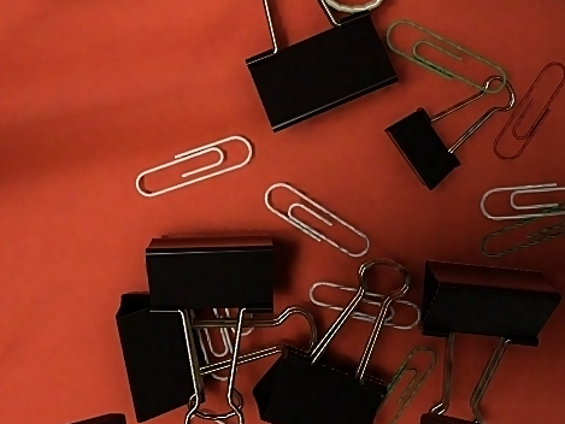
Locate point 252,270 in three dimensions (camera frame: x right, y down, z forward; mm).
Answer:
(-8, 14, 163)

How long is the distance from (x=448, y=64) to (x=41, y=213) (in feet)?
0.37

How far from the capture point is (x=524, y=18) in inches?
6.33

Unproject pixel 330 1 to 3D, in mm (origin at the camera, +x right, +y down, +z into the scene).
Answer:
(11, -49, 150)

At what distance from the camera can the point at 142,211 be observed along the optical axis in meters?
0.17

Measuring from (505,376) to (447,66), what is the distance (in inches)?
3.55

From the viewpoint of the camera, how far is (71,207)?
0.17 meters

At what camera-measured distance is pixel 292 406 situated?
0.17 meters

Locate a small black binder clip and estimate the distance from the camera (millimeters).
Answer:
(417, 146), 163 millimeters

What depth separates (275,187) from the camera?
172 millimetres

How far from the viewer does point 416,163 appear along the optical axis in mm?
163

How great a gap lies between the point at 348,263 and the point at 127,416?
78 mm

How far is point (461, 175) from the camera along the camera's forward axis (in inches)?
6.79

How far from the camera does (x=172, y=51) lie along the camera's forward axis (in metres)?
0.16
